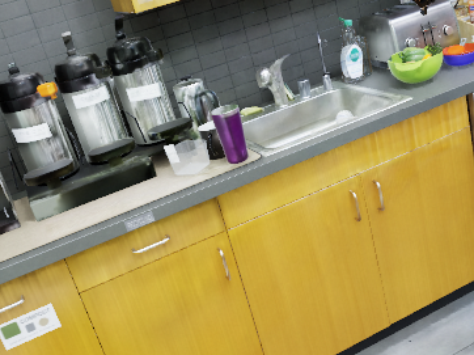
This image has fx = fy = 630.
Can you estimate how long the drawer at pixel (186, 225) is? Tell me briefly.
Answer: Around 0.44 m, longest side.
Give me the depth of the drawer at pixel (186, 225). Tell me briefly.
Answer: The drawer at pixel (186, 225) sits about 1.78 m away.
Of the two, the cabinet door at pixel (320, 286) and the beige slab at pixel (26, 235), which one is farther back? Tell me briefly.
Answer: Probably the cabinet door.
